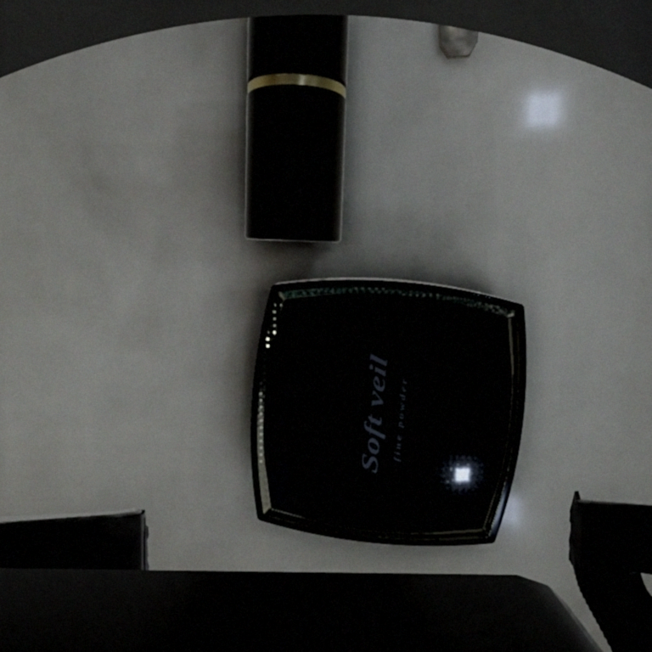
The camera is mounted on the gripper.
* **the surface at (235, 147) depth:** 6.1 in
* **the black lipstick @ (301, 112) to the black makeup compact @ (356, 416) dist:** 2.9 in
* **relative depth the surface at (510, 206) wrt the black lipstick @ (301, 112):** 1.0 in
